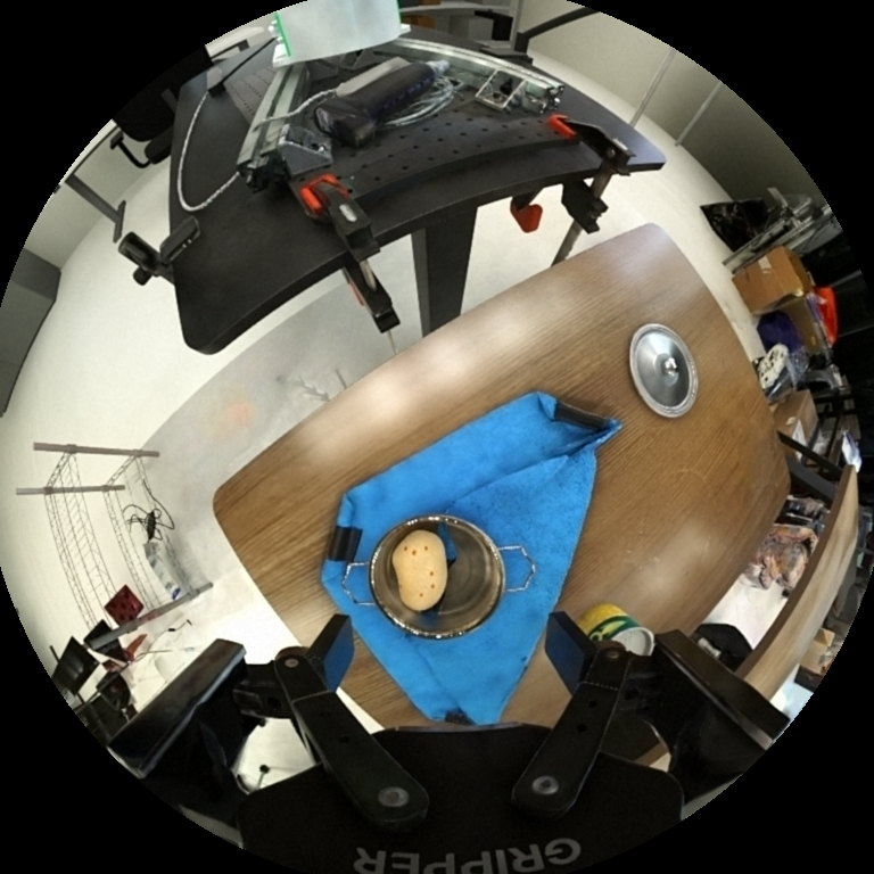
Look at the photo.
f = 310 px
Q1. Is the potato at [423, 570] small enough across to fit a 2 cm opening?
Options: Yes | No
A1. No

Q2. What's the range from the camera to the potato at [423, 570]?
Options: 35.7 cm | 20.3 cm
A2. 20.3 cm

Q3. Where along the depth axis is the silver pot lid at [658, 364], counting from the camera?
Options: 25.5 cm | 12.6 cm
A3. 25.5 cm

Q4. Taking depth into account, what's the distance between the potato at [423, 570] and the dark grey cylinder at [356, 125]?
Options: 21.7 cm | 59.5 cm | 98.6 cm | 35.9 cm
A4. 35.9 cm

